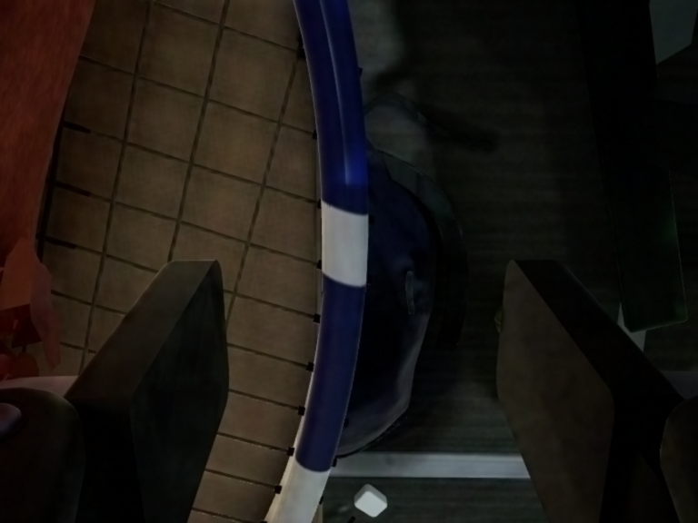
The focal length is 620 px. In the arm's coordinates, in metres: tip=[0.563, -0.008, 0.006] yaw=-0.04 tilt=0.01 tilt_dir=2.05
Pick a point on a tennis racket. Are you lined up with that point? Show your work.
Tennis racket: pixel (308, 450)
Where the gripper would land: (359, 227)
Error right in the image ≈ -0.013 m
Error up in the image ≈ -0.060 m
Image right, in the arm's axes = (cos(yaw), sin(yaw)) = (cos(-0.04), sin(-0.04)) = (0.999, -0.040)
Image up, in the arm's axes = (-sin(yaw), cos(yaw)) = (0.040, 0.999)
Move = error right × image right + error up × image up = -0.013 × (0.999, -0.040) + (-0.060) × (0.040, 0.999) = (-0.015, -0.059) m
Goal = tip + move = (0.563, -0.008) + (-0.015, -0.059) = (0.548, -0.067) m
Length of the move = √((-0.015)² + (-0.059)²) = 0.061 m
Lined up (within 0.02 m)? 0.061 ≥ 0.02, so no
